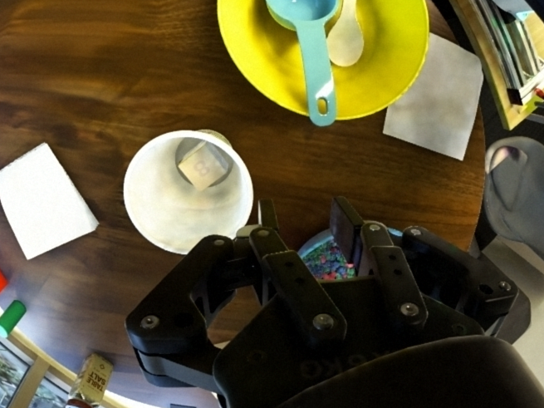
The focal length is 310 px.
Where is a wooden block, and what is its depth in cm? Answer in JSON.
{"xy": [199, 160], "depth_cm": 24.4}
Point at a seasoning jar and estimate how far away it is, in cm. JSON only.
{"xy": [98, 369], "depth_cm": 39.9}
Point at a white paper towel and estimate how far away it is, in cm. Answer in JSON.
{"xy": [52, 219], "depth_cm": 32.1}
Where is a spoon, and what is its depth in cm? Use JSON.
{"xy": [350, 48], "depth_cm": 25.6}
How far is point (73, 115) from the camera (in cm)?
28.4
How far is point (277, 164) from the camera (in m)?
0.311
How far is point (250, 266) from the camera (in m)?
0.126
